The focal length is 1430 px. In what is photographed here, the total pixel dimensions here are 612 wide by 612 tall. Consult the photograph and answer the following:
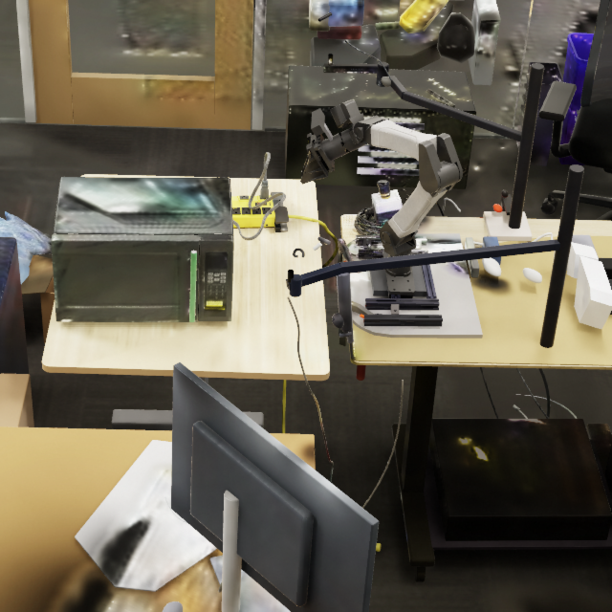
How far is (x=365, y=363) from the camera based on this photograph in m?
3.536

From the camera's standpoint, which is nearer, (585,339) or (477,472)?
(585,339)

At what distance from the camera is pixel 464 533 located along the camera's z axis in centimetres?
405.2

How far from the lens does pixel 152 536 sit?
3121 millimetres

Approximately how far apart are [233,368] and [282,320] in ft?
0.766

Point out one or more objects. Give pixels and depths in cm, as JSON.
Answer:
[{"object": "black microwave", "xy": [115, 244], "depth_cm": 342.8}, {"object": "grey cable", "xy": [266, 161], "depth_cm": 393.0}]

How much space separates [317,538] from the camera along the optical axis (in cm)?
263.6

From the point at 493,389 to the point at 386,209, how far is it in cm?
108.7

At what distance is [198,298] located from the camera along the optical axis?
3.540 m

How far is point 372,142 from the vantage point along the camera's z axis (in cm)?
361.2

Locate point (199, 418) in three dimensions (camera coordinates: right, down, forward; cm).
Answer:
(-20.8, 21.9, 279.6)

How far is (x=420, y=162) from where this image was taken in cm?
348.5

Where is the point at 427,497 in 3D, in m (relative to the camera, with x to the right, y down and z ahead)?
(0.359, 0.564, 4.213)

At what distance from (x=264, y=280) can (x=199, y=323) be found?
25.7cm

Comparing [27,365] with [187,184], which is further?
[27,365]

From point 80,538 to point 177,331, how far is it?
66.1 cm

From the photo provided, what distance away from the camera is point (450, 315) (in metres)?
3.683

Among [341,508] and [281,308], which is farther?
[281,308]
